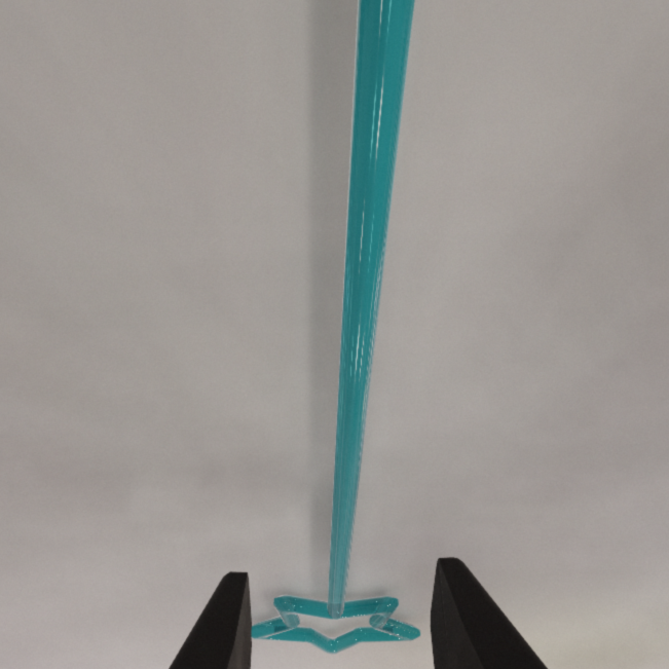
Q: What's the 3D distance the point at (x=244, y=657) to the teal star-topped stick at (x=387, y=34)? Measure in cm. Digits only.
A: 8.0
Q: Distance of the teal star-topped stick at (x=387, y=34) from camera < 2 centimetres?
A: No
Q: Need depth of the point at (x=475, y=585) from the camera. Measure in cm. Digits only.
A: 9.0
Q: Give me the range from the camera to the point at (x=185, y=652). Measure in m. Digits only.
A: 0.079
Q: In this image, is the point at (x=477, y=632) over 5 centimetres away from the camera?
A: Yes
